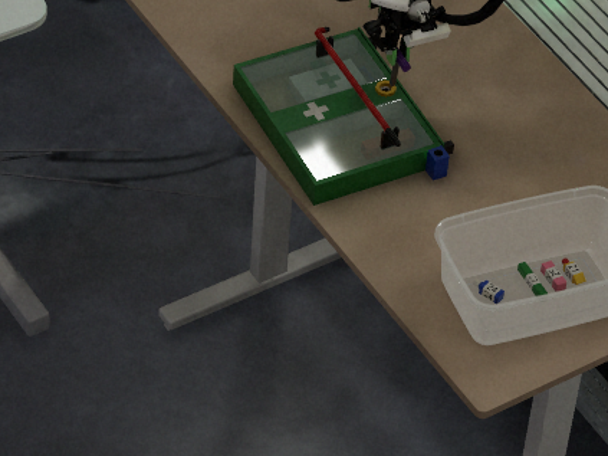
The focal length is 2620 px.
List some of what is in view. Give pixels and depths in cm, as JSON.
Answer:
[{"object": "crowbar", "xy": [387, 130], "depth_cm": 447.0}, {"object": "white storage bin", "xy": [487, 253], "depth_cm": 435.9}]

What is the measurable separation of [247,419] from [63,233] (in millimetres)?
624

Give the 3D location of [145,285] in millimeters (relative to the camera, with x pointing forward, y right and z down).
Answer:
(5477, -329, 120)

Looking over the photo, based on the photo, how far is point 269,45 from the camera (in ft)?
15.486

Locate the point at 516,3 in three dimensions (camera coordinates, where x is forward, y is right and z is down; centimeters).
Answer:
(503.8, 40.8, -43.1)

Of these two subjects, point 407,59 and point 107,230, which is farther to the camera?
point 107,230

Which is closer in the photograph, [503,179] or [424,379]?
[503,179]

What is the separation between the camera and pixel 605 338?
14.036 ft

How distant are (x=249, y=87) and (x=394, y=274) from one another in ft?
1.506

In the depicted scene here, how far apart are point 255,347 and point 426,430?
40.0cm

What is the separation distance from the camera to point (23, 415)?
5221 mm

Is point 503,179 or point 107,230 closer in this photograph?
point 503,179

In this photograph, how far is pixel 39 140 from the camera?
18.853ft

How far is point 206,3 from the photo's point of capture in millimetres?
4788

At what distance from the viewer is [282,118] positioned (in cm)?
452.1

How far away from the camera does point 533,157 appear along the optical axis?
4560 millimetres

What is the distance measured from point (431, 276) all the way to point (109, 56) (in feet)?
5.836

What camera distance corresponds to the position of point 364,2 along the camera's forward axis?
4.815m
